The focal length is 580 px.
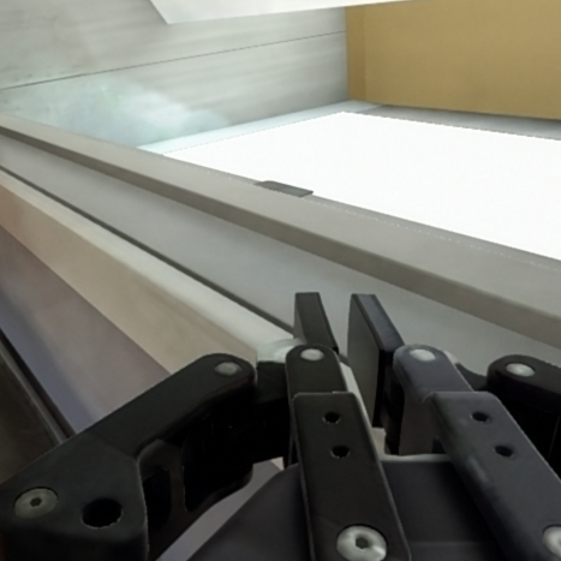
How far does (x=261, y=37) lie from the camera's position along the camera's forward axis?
1483mm

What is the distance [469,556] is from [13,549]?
62mm

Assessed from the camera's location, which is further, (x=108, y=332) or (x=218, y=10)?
(x=218, y=10)

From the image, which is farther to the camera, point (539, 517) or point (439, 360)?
point (439, 360)

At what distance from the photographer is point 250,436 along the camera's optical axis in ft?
0.404

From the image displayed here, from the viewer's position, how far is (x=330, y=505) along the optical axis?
0.078 meters

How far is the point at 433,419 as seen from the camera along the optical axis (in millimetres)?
104

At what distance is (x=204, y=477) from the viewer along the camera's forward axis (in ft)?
0.400

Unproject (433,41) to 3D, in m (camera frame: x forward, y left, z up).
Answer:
(1.422, -0.361, 0.570)

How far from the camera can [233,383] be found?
0.115 meters

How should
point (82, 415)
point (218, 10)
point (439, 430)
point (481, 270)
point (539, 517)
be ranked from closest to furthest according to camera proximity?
1. point (539, 517)
2. point (439, 430)
3. point (481, 270)
4. point (82, 415)
5. point (218, 10)

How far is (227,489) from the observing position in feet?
0.397

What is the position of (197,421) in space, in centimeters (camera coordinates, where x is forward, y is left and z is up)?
(10.8, 1.6, -2.6)

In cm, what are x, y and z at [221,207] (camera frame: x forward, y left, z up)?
(39.0, 4.0, 4.9)

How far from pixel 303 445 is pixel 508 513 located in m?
0.030

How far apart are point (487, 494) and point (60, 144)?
2.136 ft

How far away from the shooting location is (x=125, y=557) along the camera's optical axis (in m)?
0.078

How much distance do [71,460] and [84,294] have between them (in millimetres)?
391

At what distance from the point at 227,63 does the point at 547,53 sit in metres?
0.711

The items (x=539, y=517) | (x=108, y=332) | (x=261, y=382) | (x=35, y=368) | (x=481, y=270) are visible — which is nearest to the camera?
(x=539, y=517)

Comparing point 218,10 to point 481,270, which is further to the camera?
point 218,10

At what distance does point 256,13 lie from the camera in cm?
103.6

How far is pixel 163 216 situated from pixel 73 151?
25.0 cm
